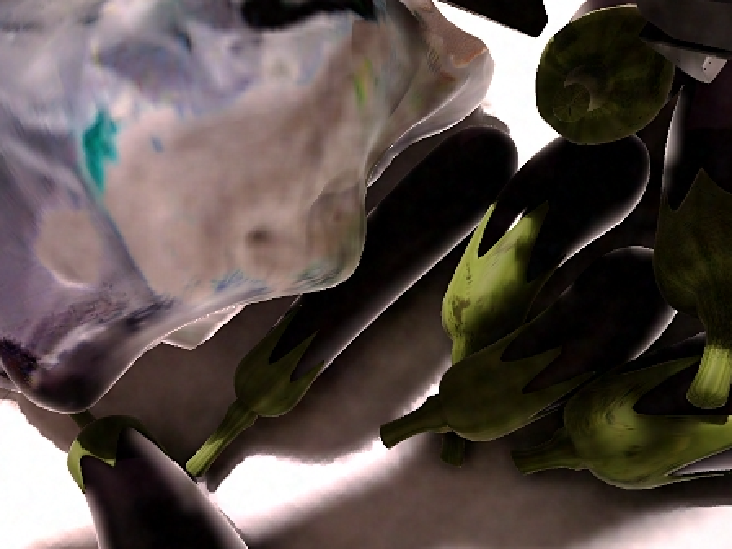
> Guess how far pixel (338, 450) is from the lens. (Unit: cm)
Around 26.9 cm
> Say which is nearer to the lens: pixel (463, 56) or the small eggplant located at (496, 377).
The small eggplant located at (496, 377)
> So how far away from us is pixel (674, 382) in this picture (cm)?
Around 18.4 cm
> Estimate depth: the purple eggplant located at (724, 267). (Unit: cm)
Around 18.1 cm
